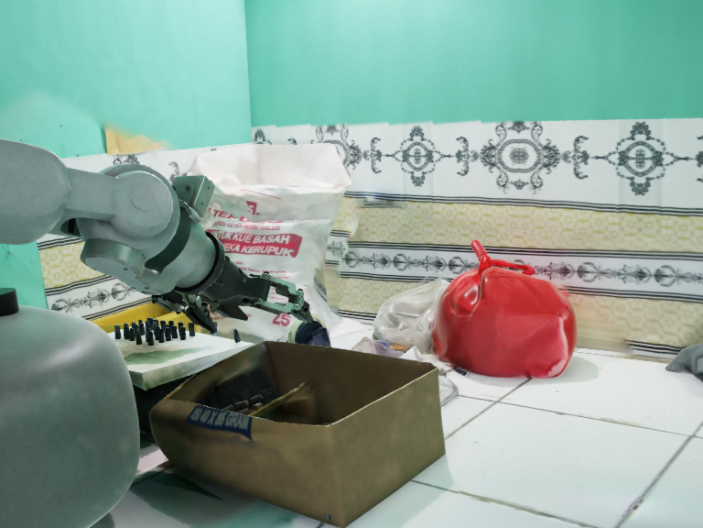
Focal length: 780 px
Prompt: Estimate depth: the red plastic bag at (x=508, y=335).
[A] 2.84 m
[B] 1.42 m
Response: [B] 1.42 m

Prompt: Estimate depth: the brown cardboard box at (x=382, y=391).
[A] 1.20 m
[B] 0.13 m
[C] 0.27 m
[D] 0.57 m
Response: [A] 1.20 m

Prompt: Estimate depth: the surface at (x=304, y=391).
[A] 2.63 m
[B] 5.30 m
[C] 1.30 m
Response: [C] 1.30 m

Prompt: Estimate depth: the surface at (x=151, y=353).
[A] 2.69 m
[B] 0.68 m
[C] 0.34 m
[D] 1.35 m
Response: [D] 1.35 m

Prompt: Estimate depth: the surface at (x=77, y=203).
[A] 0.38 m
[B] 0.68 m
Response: [B] 0.68 m

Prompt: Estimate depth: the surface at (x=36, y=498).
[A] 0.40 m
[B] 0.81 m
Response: [B] 0.81 m

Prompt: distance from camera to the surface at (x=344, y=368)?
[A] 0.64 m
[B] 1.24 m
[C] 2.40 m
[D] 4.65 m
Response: [B] 1.24 m

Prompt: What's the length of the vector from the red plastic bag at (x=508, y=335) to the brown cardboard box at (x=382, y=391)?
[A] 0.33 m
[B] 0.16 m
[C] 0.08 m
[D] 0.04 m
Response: [A] 0.33 m

